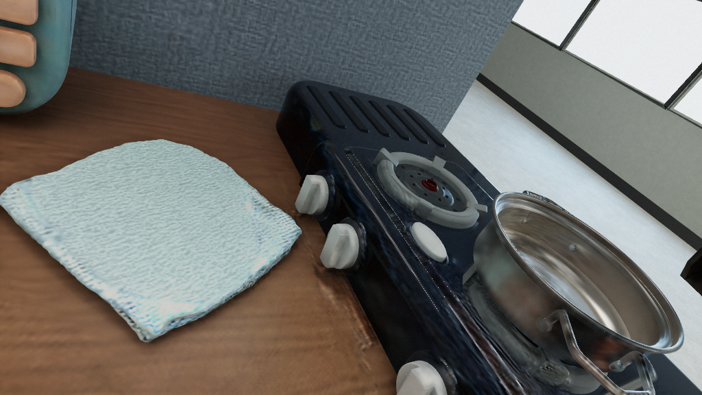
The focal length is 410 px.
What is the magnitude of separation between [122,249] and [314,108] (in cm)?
18.7

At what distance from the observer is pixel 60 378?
14.8 cm

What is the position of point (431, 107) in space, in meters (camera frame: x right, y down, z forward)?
(0.101, -0.113, 0.511)

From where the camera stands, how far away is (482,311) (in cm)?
20.2

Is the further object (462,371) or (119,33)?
(119,33)

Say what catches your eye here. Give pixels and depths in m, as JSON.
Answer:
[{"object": "light blue cloth", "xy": [154, 259], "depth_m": 0.198}, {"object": "silver pot", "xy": [577, 304], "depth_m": 0.228}, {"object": "white stove button", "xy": [432, 249], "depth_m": 0.226}, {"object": "stove knob", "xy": [308, 195], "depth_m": 0.271}]

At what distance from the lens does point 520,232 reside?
0.249 meters

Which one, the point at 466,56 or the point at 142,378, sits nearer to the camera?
the point at 142,378

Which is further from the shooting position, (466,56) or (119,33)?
(466,56)

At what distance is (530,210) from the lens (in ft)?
0.785

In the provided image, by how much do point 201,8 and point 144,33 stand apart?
5.0cm

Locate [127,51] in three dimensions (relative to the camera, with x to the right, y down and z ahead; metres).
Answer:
(-0.186, -0.122, 0.338)

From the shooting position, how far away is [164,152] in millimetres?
266

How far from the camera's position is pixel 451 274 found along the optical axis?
8.74 inches

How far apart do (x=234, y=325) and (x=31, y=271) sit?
8.9cm

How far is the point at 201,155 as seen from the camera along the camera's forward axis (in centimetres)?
28.0

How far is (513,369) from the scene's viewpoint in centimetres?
18.3

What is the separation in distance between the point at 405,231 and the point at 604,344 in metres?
0.110
